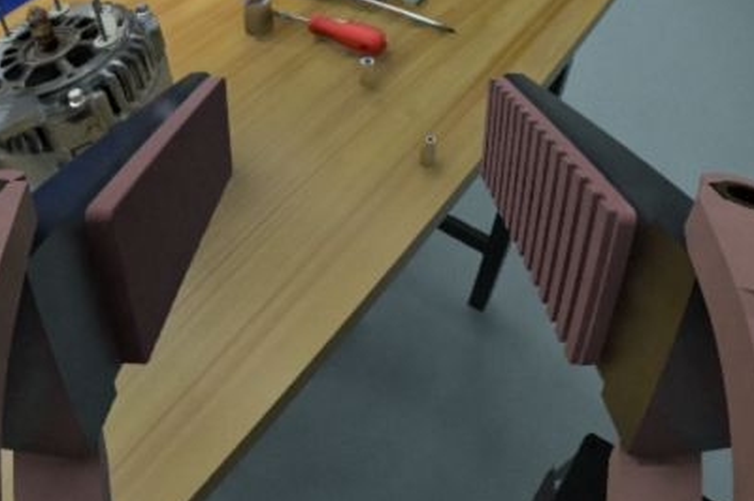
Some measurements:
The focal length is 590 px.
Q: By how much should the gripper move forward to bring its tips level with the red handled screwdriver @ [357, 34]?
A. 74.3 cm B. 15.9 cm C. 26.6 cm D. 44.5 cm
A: D.
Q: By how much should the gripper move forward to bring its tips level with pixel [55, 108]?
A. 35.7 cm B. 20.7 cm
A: B.
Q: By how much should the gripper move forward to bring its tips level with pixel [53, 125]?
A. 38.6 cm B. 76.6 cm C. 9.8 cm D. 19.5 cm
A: D.
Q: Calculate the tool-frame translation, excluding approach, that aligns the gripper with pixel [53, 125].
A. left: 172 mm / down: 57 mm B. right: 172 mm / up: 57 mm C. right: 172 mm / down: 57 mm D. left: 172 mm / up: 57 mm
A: A.
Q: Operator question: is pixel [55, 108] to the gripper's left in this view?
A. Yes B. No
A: A.
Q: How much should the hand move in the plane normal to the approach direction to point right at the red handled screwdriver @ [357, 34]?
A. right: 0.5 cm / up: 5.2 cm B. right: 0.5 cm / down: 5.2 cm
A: B.
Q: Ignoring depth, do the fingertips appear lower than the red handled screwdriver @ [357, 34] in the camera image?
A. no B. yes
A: B.
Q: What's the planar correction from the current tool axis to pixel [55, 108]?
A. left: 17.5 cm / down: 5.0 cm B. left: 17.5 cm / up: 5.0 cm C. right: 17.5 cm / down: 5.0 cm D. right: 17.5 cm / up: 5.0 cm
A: A.
